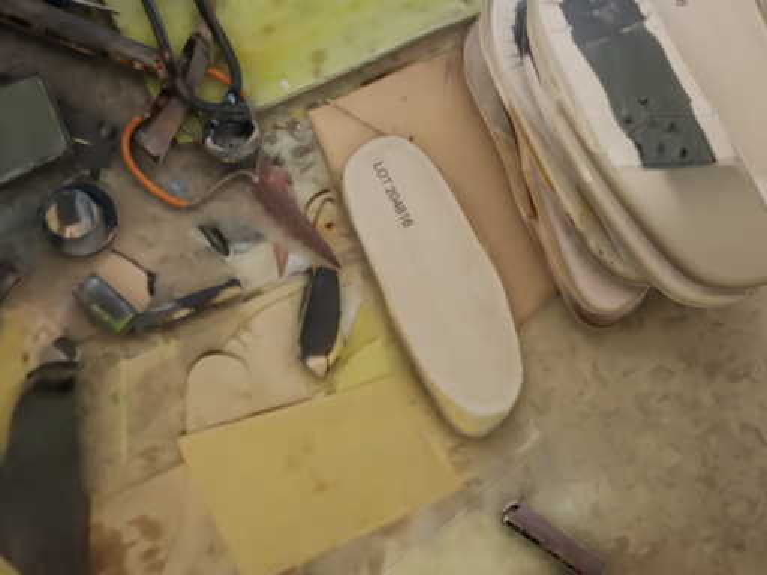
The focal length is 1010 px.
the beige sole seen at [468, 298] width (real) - 9.2 centimeters.
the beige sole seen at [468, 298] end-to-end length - 25.0 centimeters.
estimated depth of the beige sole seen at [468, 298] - 81.2 centimeters.
